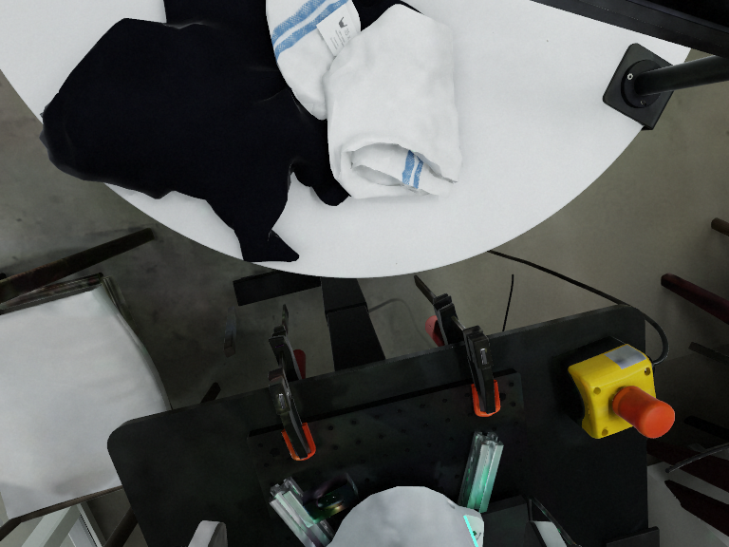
Input: please estimate depth for the yellow emergency stop box at <602, 374>
(Unit: centimetres) Reply in plain English.
Output: Looks like 45.2 cm.
Input: What vertical offset, in the gripper frame, lies between the white cloth at <393, 138> and the gripper's approach axis in centimetres? Reply in plain English.
Output: I'd say 13.7 cm up.
Input: Along the direction of approach, how far does the white cloth at <393, 138> lie ahead of the tips in centimetres? Reply in plain English.
Output: Around 37.3 cm forward.
Input: In the approach direction, what's the distance between the fingertips and the surface at <218, 141> in centimetres? Reply in plain English.
Output: Roughly 36.9 cm.
Input: If the end effector should aim straight at the surface at <341, 81>, what in-plane move is needed in centimetres? Reply in plain English.
Output: Adjust 2.7 cm left and 19.4 cm up.
Input: Compared with the jaws, is the yellow emergency stop box at <602, 374> on the left or the right? Reply in plain English.
Output: The yellow emergency stop box at <602, 374>? right.
Input: Align with the surface at <248, 503>: left or right? Reply in plain English.
Output: That's left.
Input: how much sideways and how much vertical for the gripper to target the surface at <218, 141>
(Unit: centimetres) Reply in plain English.
Output: Go 15.6 cm left and 13.4 cm up.
